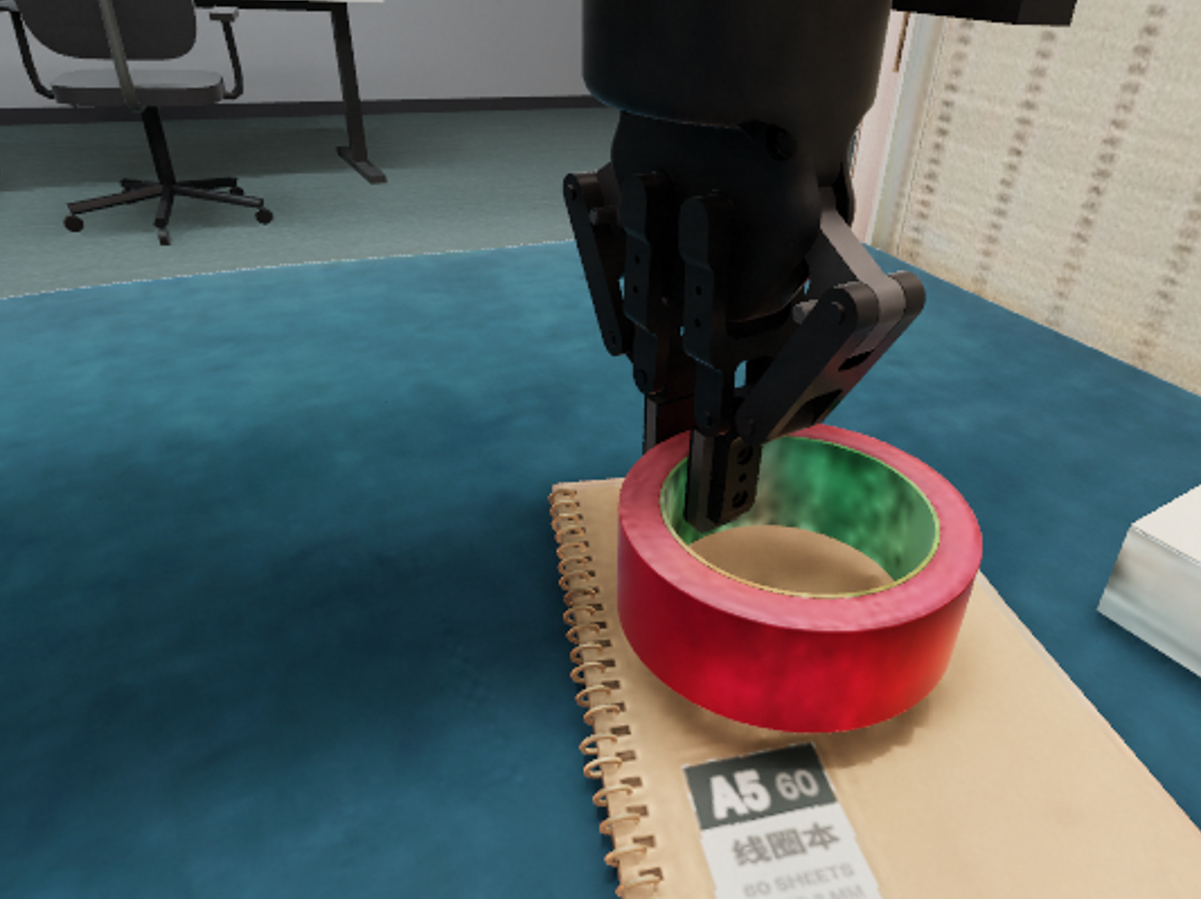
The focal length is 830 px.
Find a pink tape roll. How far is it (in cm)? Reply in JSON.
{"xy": [812, 652], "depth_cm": 19.9}
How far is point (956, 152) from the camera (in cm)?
60.7
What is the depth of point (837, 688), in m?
0.205
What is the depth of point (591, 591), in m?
0.272
